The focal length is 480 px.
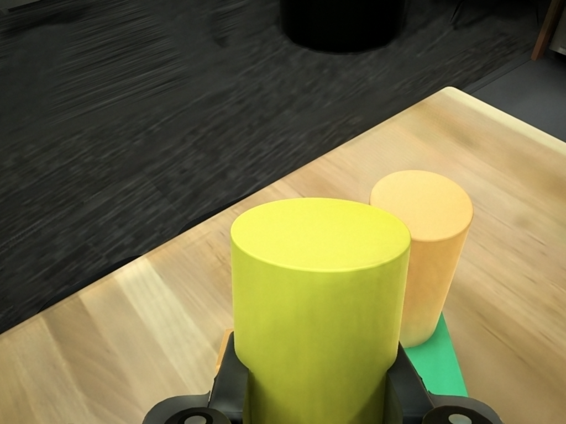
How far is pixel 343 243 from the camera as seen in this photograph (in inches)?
3.79

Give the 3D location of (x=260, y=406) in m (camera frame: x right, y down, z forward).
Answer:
(-0.005, 0.041, 0.103)

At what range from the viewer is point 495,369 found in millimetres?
294

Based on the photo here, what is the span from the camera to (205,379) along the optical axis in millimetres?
297

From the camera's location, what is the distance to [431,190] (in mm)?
186

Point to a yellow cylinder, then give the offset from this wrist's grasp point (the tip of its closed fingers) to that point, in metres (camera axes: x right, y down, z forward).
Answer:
(303,355), offset (-0.004, -0.013, -0.034)

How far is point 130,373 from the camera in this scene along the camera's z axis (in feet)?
0.99

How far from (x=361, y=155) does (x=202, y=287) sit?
190 millimetres

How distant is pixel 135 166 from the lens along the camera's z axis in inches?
77.19

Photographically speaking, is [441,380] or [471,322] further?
[471,322]

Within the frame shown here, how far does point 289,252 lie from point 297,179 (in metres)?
0.33

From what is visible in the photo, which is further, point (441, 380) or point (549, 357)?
point (549, 357)

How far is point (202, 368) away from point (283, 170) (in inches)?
64.35

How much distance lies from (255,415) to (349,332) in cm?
3.2

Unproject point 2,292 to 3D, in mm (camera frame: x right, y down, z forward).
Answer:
(-898, 257, 1550)

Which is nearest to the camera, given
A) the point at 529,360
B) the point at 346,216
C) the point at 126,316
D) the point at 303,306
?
the point at 303,306

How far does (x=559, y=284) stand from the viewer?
33.4cm

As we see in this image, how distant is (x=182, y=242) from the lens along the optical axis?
37.5 centimetres
